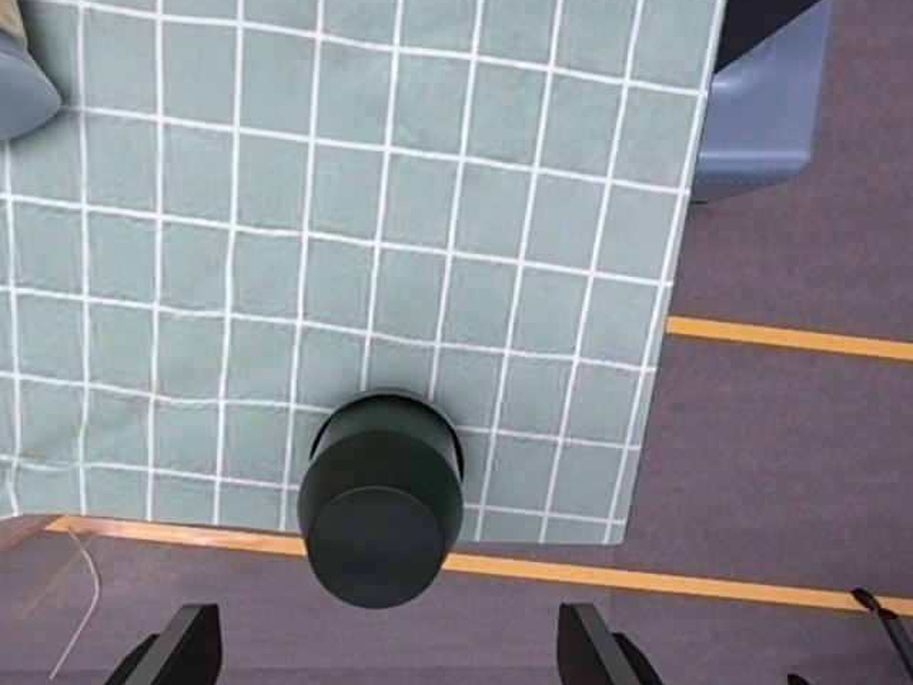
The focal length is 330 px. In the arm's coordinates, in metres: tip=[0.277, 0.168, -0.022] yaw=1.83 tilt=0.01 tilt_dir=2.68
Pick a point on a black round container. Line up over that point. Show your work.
Black round container: at (412, 498)
Spot straight below the gripper: (395, 529)
Offset right in the image ≈ 0.006 m
Offset up in the image ≈ 0.012 m
Image right, in the arm's axes = (cos(yaw), sin(yaw)) = (cos(1.83), sin(1.83)) = (-0.256, 0.967)
Image up, in the arm's axes = (-sin(yaw), cos(yaw)) = (-0.967, -0.256)
Move = offset right × image right + offset up × image up = 0.006 × (-0.256, 0.967) + 0.012 × (-0.967, -0.256) = (-0.013, 0.003) m
Target = tip + move = (0.277, 0.168) + (-0.013, 0.003) = (0.264, 0.171) m
Distance to move = √((-0.013)² + 0.003²) = 0.013 m
Lined up before the move (within 0.02 m)? 0.013 < 0.02, so yes
